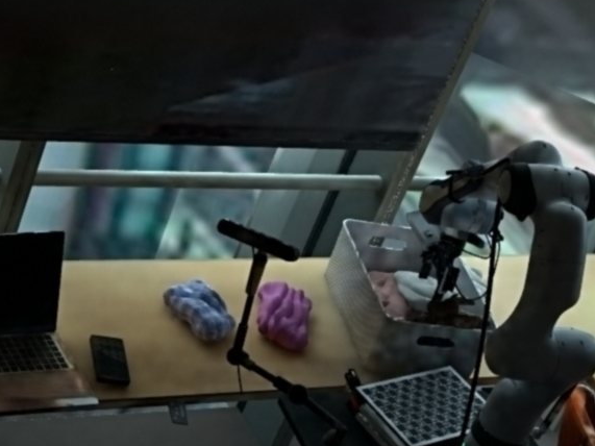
Before I go further, how long is the blue checked cloth at 205,311 in cm? A rough figure will do.
16
Measure the black slab at 106,367 to the calibration board at 414,413, straight line. (Unit: cm) A rough figure will do.
67
